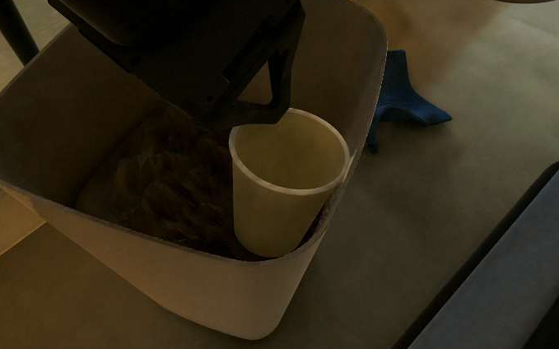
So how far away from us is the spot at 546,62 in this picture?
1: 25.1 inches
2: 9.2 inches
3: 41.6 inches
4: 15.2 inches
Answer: 1: 25.1 inches
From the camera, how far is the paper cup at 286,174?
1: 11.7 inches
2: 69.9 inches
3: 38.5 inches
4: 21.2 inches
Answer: 1: 11.7 inches
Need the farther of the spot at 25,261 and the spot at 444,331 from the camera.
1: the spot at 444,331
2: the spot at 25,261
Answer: 2: the spot at 25,261
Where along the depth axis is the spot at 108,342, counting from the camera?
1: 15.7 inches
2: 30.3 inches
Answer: 1: 15.7 inches
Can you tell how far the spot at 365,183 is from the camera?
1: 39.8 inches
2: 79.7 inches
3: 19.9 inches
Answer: 3: 19.9 inches
